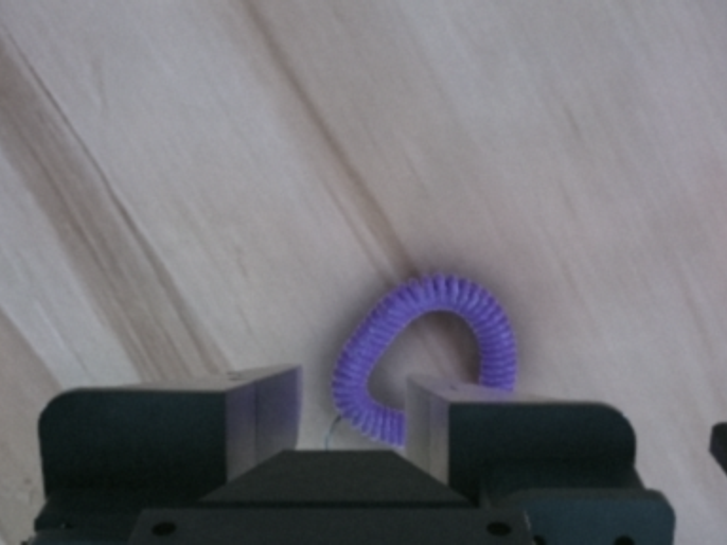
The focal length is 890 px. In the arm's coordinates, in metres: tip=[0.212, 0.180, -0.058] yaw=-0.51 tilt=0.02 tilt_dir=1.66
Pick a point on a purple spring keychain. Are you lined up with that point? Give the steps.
Purple spring keychain: at (372, 337)
Going straight down, the gripper lands at: (357, 344)
Error right in the picture ≈ 0.004 m
Error up in the picture ≈ 0.003 m
Picture right, in the arm's axes = (cos(yaw), sin(yaw)) = (cos(-0.51), sin(-0.51)) = (0.873, -0.488)
Picture up, in the arm's axes = (-sin(yaw), cos(yaw)) = (0.488, 0.873)
Move = error right · picture right + error up · picture up = 0.004 · (0.873, -0.488) + 0.003 · (0.488, 0.873) = (0.005, 0.001) m
Goal = tip + move = (0.212, 0.180) + (0.005, 0.001) = (0.217, 0.181) m
Length of the move = √(0.005² + 0.001²) = 0.005 m
Lined up (within 0.02 m)? 0.005 < 0.02, so yes
